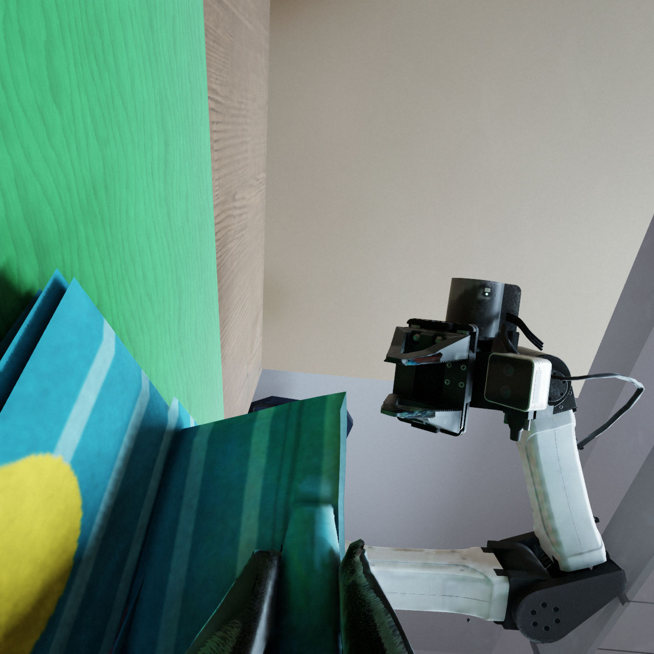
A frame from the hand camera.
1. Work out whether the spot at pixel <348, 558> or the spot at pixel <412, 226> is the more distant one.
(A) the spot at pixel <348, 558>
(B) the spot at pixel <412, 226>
B
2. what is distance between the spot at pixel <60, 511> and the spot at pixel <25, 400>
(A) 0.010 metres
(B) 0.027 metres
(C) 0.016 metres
B
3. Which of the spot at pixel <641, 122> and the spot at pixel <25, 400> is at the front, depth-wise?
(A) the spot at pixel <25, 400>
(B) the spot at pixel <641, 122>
A
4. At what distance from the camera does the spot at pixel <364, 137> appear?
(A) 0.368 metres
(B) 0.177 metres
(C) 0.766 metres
C
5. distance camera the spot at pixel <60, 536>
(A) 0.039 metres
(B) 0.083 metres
B
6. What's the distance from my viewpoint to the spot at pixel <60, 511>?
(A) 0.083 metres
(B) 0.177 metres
A
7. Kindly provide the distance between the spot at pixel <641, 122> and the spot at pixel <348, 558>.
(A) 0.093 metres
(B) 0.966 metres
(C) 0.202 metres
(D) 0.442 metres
B
